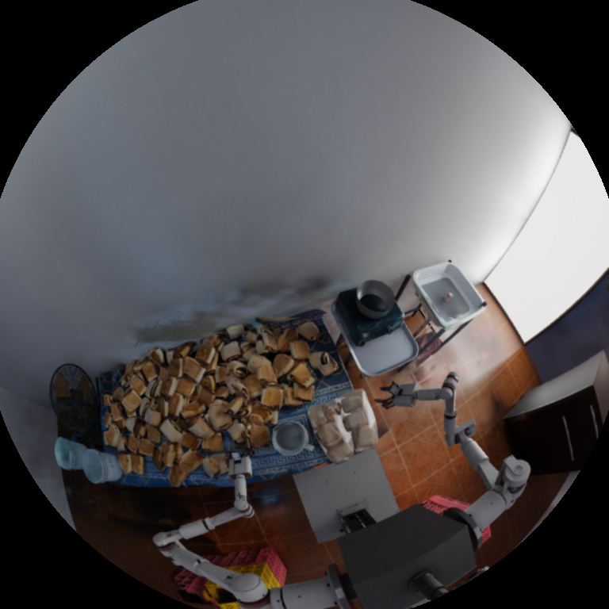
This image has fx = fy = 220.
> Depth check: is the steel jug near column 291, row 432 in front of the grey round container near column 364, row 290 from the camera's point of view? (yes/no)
Yes.
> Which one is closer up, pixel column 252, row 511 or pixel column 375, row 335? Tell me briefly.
Pixel column 252, row 511.
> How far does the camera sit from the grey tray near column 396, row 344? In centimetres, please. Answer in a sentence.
I'd estimate 115.8 cm.
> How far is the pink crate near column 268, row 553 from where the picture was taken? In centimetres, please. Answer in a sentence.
I'd say 85.9 cm.
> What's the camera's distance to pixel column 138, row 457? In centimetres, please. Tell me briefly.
Somewhere near 78.0 cm.
